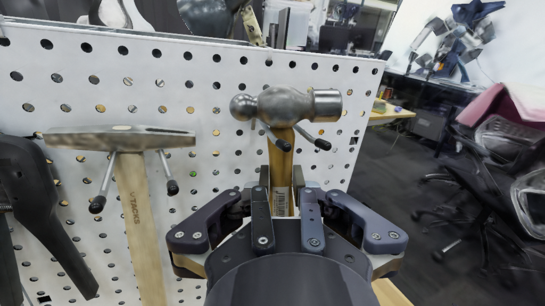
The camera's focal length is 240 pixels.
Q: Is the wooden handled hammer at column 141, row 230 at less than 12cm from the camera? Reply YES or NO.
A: NO
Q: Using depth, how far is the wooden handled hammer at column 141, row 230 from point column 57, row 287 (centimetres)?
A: Looks like 16.3cm.
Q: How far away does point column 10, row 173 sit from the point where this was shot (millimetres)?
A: 196mm or so.
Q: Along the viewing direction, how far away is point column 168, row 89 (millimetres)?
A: Point column 168, row 89 sits about 223mm away.
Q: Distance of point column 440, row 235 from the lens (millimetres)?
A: 1701mm from the camera.
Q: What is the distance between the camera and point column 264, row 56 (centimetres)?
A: It's about 23.3cm away.
